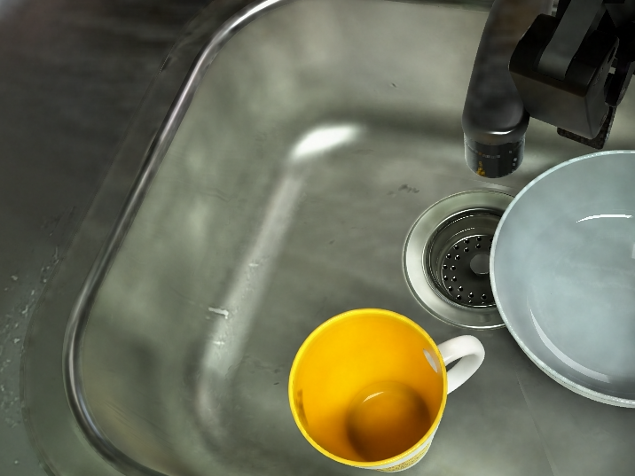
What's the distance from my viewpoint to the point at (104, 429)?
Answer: About 407 mm from the camera.
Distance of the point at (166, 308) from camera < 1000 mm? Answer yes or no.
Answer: Yes.
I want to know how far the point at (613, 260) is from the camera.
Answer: Roughly 523 mm from the viewpoint.
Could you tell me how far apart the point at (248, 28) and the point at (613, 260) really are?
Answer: Somewhere around 313 mm.
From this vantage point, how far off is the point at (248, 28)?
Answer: Depth: 522 mm.
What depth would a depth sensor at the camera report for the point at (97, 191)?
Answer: Looks like 475 mm.
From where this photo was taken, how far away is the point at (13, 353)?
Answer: Approximately 433 mm.
